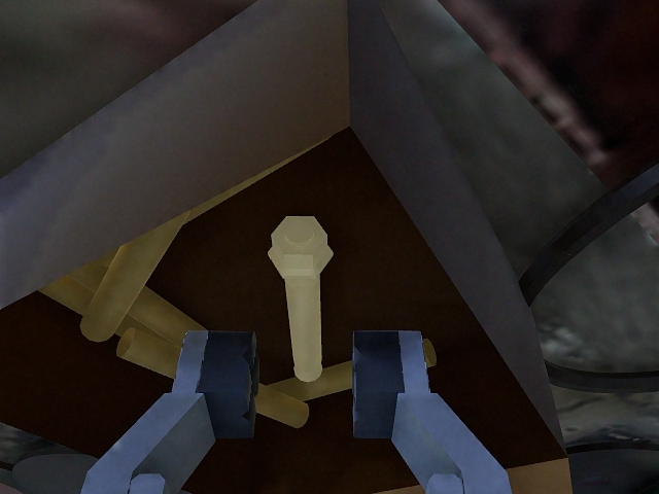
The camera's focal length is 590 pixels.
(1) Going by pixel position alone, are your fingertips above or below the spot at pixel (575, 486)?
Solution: The fingertips appear above the spot at pixel (575, 486) in the photo.
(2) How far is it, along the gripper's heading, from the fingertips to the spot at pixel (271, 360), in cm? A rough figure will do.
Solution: Roughly 2 centimeters.
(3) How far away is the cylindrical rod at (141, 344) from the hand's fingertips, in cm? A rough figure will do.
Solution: I'd put it at 4 centimeters.
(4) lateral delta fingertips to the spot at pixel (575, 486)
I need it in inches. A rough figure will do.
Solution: Maybe 5 inches to the right.
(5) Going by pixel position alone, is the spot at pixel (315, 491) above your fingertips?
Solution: No.
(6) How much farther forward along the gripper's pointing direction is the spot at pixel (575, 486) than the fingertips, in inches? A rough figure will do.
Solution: Approx. 2 inches.
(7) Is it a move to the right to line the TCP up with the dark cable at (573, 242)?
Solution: yes
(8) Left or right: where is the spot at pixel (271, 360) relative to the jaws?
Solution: Easy: left.
